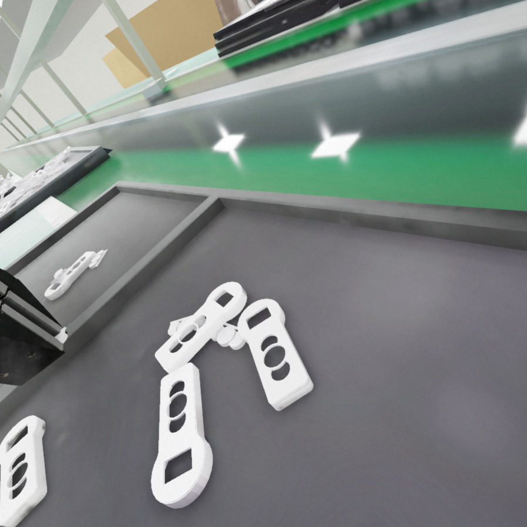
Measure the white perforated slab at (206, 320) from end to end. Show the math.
True size ≈ 5.7 cm
Edge pixels: (161, 366), (241, 286)
Size in the image = √((241 - 161)² + (366 - 286)²) = 113 px
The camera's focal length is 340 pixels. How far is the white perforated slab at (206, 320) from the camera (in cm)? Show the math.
Distance from the camera = focal length × true size / size in the image = 340 × 5.7 / 113 = 17.2 cm
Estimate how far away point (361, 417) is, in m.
0.121
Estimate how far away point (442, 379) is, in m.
0.119
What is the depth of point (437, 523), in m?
0.093
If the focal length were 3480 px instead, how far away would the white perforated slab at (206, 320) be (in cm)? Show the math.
Distance from the camera = focal length × true size / size in the image = 3480 × 5.7 / 113 = 175.5 cm
